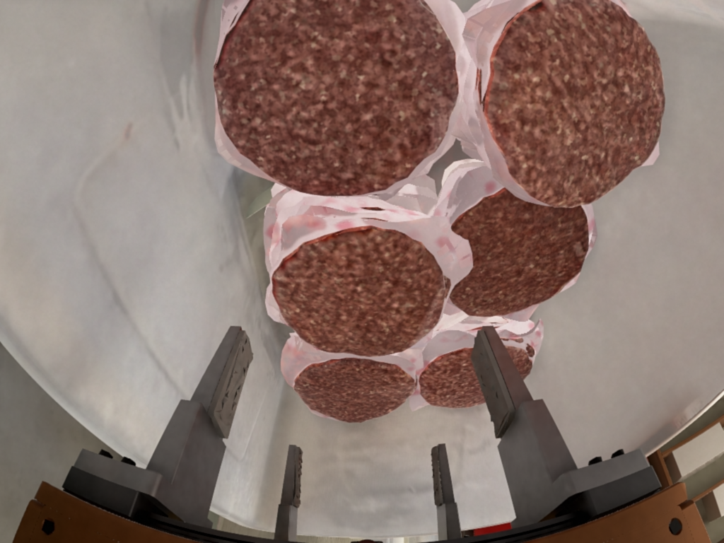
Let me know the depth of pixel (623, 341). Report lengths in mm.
approx. 188 mm
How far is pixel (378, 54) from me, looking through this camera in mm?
approx. 137 mm
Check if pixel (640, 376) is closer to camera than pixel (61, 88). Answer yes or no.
no
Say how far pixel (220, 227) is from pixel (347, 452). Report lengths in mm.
approx. 268 mm
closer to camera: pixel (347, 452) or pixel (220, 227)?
pixel (220, 227)
